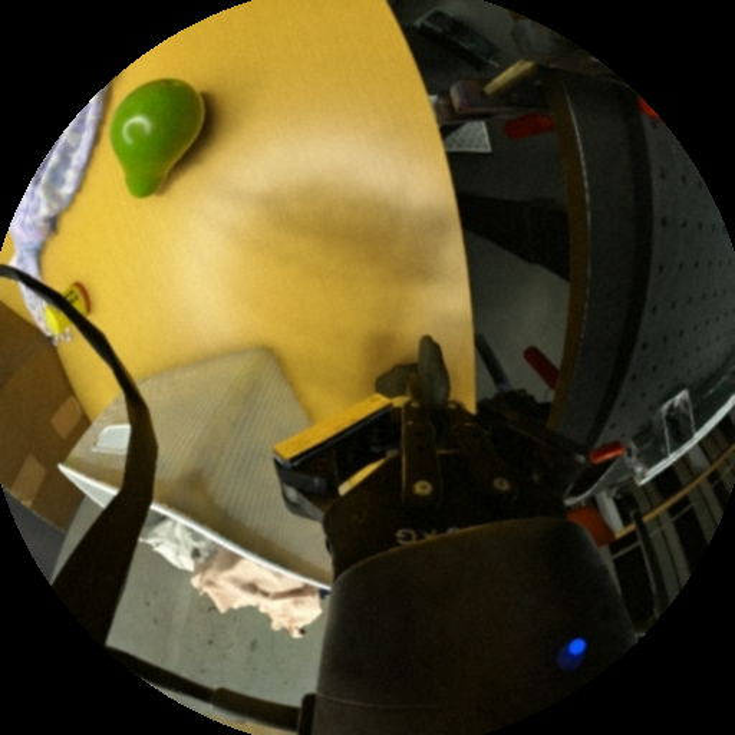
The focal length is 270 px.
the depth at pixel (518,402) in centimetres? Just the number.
22.7

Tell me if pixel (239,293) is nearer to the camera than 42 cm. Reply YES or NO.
YES.

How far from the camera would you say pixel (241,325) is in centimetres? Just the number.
21.2

